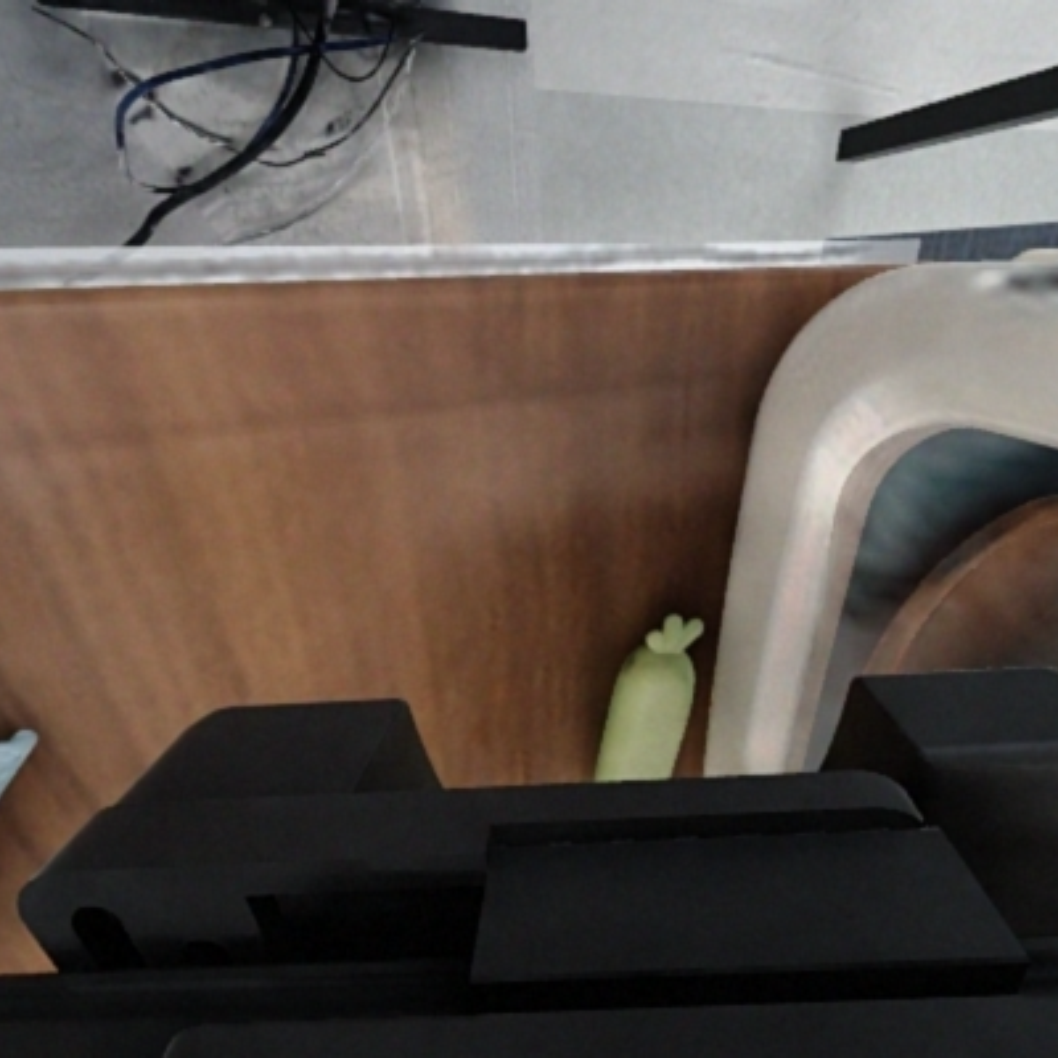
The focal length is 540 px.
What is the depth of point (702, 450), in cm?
13.0
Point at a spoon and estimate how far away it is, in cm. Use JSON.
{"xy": [636, 710], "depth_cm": 13.9}
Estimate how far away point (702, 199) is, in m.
0.775
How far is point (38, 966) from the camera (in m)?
0.123
